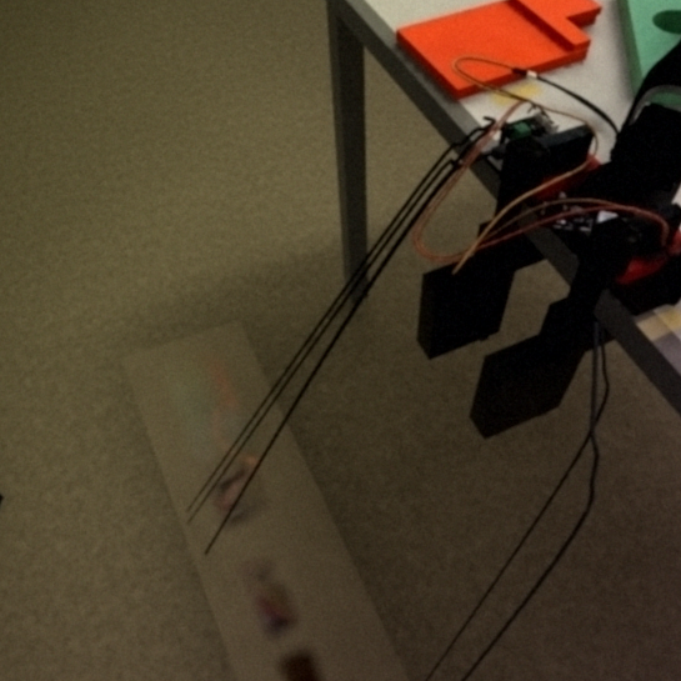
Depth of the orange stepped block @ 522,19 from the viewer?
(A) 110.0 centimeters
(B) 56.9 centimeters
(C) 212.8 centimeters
B
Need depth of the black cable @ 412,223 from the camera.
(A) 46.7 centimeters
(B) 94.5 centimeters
A
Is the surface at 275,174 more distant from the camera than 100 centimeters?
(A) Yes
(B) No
A
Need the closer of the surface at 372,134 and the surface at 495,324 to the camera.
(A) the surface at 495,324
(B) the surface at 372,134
A
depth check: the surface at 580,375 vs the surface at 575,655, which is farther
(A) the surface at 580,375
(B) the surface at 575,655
A
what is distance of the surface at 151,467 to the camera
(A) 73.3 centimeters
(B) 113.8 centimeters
B
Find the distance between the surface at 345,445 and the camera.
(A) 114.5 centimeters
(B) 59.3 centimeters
A
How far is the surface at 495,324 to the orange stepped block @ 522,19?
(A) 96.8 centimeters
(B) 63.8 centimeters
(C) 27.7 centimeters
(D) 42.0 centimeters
C
